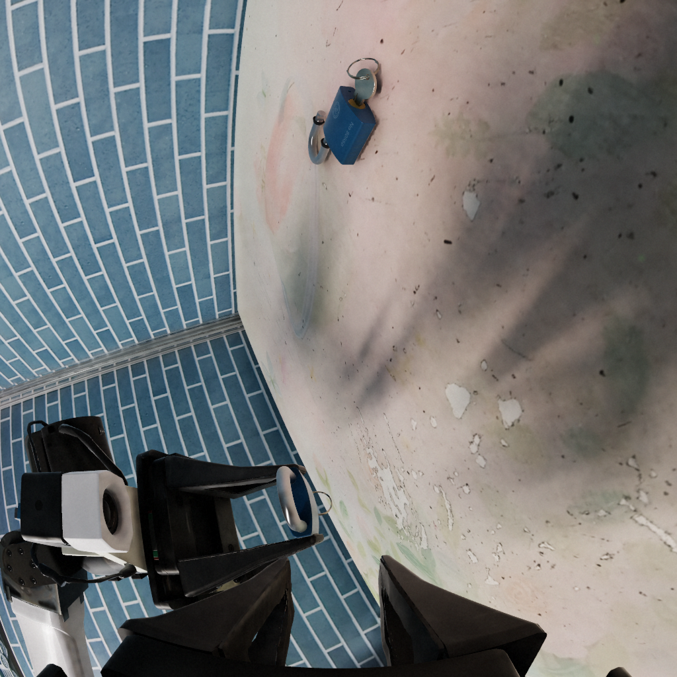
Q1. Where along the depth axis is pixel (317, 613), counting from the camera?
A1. 48.3 cm

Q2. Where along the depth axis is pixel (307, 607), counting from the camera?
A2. 48.6 cm

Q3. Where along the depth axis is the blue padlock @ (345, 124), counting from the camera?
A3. 16.0 cm

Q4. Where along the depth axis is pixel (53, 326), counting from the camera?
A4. 50.6 cm

